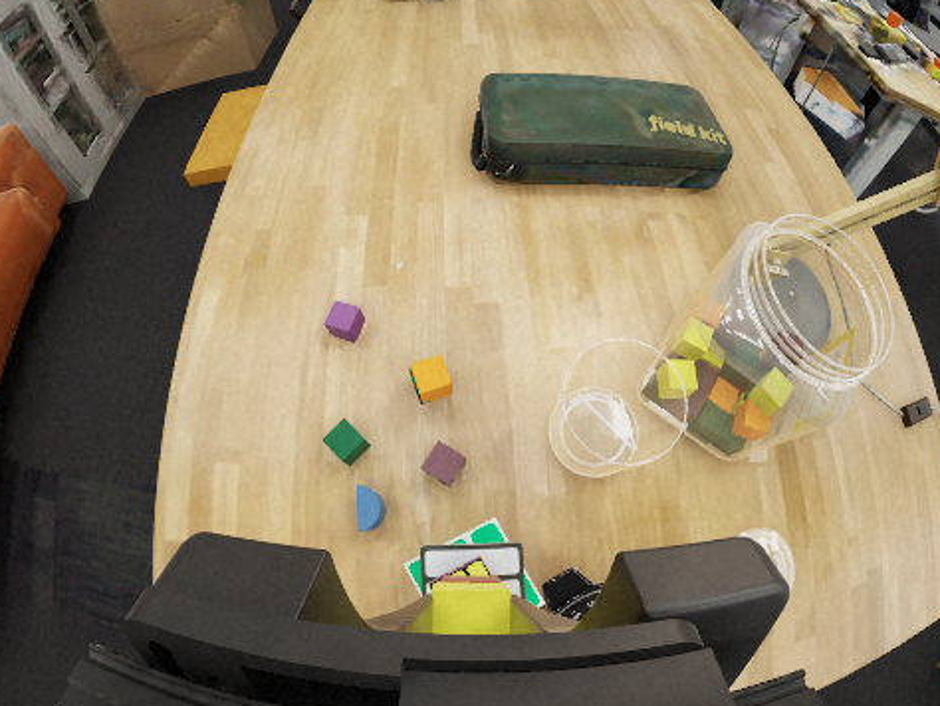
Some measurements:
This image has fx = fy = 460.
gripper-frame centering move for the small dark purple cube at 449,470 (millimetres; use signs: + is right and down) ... [-18, 72]
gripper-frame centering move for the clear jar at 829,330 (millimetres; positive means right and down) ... [299, -40]
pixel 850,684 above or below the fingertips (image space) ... below
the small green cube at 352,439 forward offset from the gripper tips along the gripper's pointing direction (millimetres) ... 203
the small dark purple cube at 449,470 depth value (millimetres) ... 341
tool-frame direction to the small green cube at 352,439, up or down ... down
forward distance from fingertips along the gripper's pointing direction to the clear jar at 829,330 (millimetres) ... 188
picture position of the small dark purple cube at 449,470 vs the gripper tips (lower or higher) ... higher
